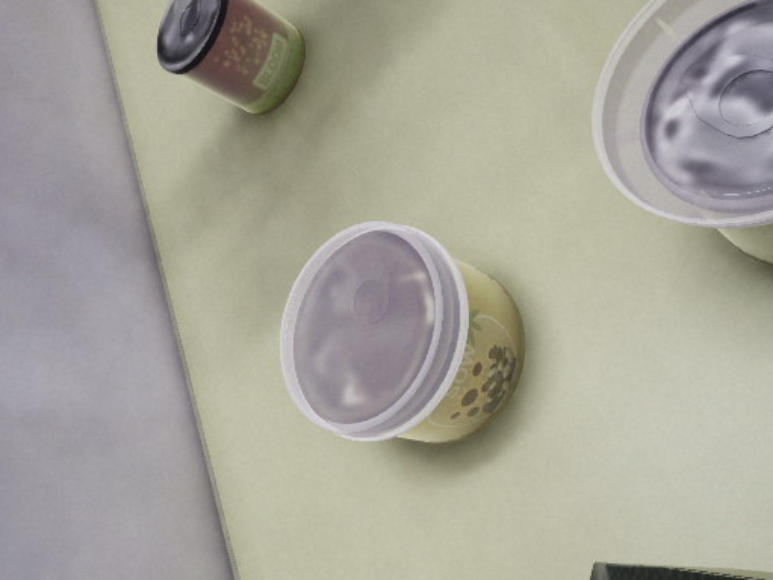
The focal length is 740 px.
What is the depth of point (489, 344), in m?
0.27
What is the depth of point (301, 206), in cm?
39.8
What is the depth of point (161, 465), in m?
0.39
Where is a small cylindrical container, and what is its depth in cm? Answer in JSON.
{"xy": [224, 21], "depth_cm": 38.2}
